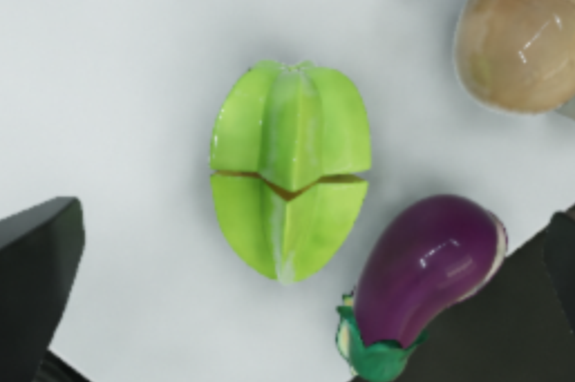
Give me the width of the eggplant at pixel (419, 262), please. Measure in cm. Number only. 3.1
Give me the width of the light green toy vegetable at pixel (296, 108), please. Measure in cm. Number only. 4.6
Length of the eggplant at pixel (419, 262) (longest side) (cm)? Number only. 7.2
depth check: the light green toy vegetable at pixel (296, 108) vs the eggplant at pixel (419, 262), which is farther eggplant
